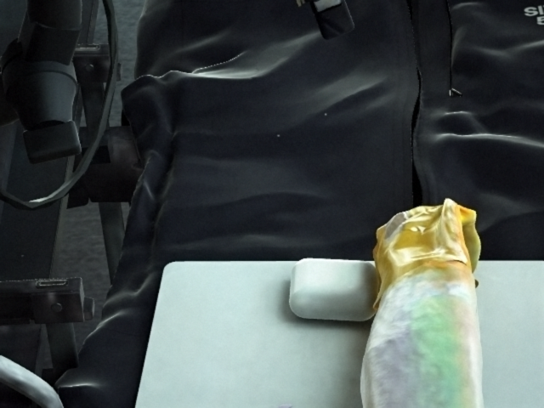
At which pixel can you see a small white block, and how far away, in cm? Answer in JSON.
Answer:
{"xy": [313, 286], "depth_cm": 131.7}

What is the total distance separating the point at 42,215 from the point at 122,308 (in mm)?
92

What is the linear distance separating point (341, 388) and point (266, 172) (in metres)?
0.232

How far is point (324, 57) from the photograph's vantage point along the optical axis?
1584 mm

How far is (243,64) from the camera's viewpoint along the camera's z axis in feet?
5.185

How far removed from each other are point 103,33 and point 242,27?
1.447m

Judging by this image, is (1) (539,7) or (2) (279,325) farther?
(1) (539,7)

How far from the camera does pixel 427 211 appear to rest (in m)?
1.308

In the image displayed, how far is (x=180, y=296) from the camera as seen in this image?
4.439 feet

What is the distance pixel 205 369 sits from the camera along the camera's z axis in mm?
1298

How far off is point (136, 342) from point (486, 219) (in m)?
0.239

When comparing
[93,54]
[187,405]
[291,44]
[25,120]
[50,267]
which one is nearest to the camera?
[25,120]

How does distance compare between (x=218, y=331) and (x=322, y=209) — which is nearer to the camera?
(x=218, y=331)

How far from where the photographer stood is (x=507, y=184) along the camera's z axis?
1.426 metres

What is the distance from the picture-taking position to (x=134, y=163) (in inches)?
60.29

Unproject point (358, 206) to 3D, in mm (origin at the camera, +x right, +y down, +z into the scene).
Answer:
(56, 2, 1427)

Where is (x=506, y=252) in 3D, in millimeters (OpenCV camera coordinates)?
(146, 31, 1372)

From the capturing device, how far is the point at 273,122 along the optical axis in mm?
1506
